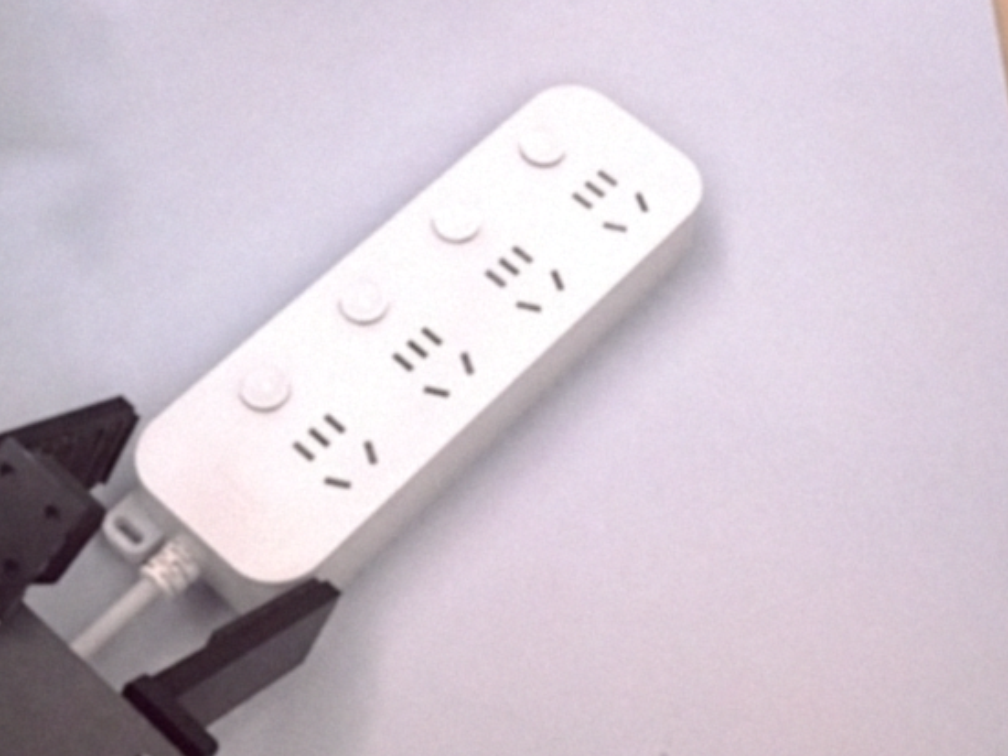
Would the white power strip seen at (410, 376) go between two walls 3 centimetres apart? no
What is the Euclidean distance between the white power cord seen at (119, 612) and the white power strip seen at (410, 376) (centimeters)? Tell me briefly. About 10.8 centimetres apart.
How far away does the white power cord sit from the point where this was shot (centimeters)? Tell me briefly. Estimated at 51.8 centimetres.
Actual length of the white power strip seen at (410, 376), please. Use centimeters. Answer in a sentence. That's around 21.7 centimetres.
